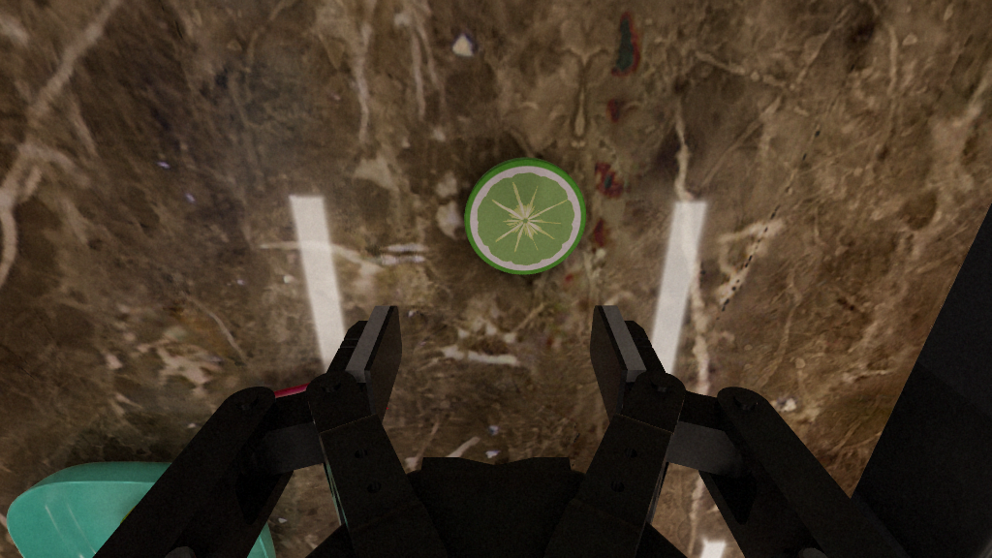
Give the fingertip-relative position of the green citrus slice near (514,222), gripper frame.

Head 1 centimetre to the right, 2 centimetres up and 5 centimetres forward.

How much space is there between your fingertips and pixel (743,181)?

Pixel (743,181) is 12 centimetres away.

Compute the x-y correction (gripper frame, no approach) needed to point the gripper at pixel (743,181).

The in-plane displacement from the gripper axis to pixel (743,181) amounts to 10 centimetres to the right and 4 centimetres up.

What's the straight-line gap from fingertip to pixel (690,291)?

About 11 centimetres from pixel (690,291).

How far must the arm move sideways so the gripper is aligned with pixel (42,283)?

It comes to 20 centimetres to the left.

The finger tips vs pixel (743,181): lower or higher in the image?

The finger tips are lower in the image.

